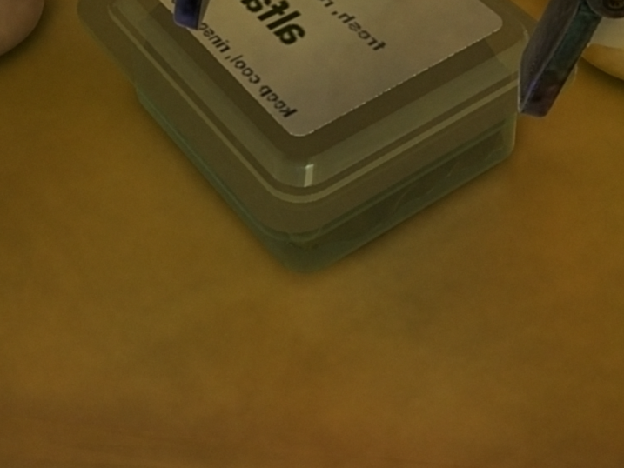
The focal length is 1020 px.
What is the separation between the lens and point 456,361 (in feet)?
1.11

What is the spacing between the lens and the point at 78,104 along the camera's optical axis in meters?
0.41

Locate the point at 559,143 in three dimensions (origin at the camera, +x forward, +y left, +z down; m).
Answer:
(0.394, -0.095, -0.035)

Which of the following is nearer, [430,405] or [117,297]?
[430,405]

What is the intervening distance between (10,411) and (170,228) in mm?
87

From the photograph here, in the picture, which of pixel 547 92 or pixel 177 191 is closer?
pixel 547 92

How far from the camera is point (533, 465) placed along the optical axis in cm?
31.5

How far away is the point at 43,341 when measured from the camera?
13.61 inches

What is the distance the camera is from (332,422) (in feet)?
1.07

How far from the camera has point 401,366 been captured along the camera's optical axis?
13.26 inches

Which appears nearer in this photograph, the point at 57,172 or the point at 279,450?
the point at 279,450

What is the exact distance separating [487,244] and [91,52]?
187 mm

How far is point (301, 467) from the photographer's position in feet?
1.04

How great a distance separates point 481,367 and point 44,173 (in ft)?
0.59

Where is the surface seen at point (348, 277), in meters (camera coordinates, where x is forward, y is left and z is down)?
(0.358, -0.013, 0.015)

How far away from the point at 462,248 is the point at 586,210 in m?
0.05

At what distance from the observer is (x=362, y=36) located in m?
0.35
